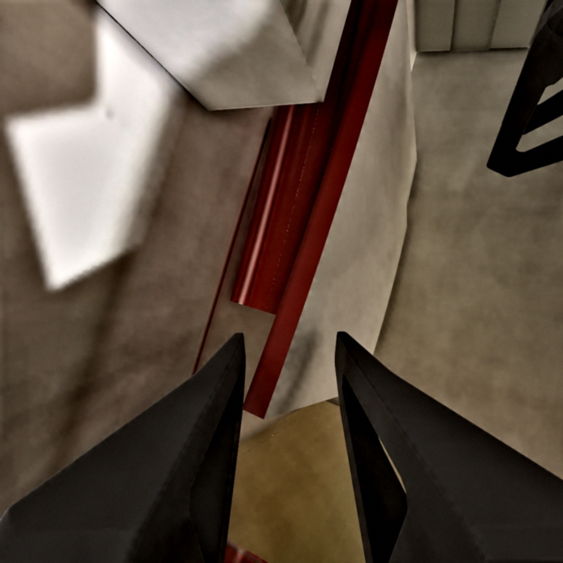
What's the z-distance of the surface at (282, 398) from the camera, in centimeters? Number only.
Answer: 10.5
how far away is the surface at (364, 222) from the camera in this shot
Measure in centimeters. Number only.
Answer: 14.2
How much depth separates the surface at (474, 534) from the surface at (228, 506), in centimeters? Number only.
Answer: 5.0
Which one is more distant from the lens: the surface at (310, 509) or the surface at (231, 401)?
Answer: surface at (310, 509)
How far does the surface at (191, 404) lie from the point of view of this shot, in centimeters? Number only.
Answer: 6.5
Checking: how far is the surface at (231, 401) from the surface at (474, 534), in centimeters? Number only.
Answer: 7.4
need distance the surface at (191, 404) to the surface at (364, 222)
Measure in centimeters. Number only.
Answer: 10.7
